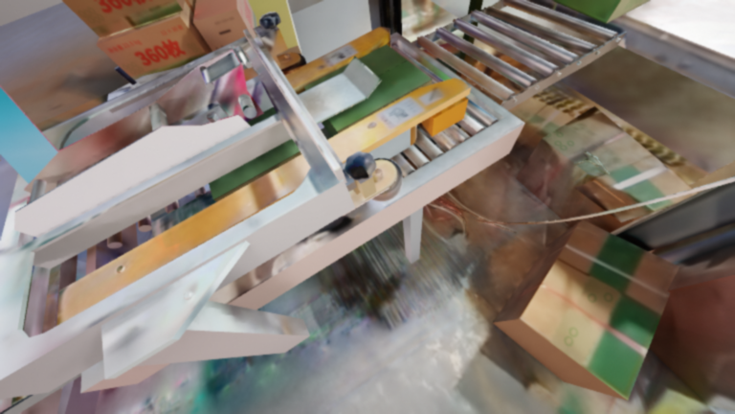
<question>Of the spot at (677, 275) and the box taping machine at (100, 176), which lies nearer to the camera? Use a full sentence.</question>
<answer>Between the spot at (677, 275) and the box taping machine at (100, 176), the one that comes first in depth is the box taping machine at (100, 176).</answer>
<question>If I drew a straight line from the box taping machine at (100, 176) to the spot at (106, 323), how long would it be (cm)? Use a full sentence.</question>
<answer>The distance from the box taping machine at (100, 176) to the spot at (106, 323) is 23.0cm.</answer>
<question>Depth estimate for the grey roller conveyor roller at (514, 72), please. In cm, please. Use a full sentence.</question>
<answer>The distance between the camera and the grey roller conveyor roller at (514, 72) comes out to 63.0cm.</answer>
